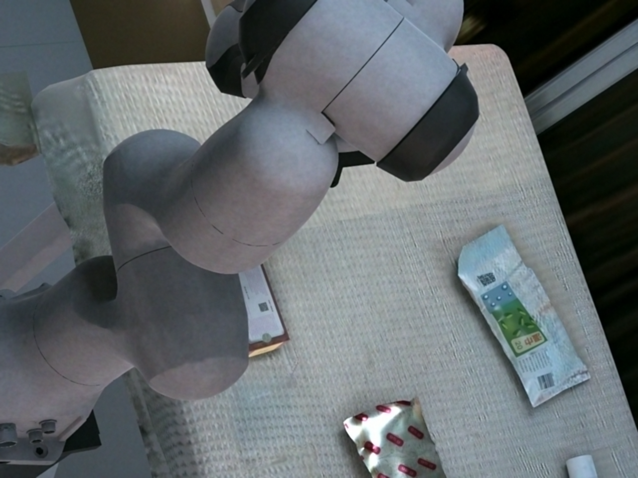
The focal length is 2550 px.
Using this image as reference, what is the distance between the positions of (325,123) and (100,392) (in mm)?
551

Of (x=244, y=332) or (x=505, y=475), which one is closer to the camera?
(x=244, y=332)

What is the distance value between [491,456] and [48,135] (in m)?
0.615

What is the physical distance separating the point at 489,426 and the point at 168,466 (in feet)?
1.297

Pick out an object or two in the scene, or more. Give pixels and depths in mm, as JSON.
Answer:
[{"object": "foil packet", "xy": [402, 435], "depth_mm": 2781}]

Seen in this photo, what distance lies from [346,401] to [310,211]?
2.328ft

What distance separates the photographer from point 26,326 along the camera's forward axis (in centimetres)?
247.9

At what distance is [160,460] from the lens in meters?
2.736

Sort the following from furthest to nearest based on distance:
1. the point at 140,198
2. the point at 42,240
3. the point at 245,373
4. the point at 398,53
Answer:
1. the point at 42,240
2. the point at 245,373
3. the point at 140,198
4. the point at 398,53

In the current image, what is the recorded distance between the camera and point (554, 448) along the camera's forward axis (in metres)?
2.936

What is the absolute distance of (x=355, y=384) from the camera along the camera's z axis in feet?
9.260

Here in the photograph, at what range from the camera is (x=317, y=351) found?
281.4 cm

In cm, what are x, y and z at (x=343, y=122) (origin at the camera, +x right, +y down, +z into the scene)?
(2.0, -9.5, 208.8)

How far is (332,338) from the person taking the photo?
283.0cm

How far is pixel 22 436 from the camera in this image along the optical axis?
8.415 feet

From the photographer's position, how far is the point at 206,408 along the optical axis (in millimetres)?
2710

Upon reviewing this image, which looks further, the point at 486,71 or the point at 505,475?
the point at 486,71

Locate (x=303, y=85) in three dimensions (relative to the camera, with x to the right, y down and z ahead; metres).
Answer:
(-0.013, -0.125, 2.080)
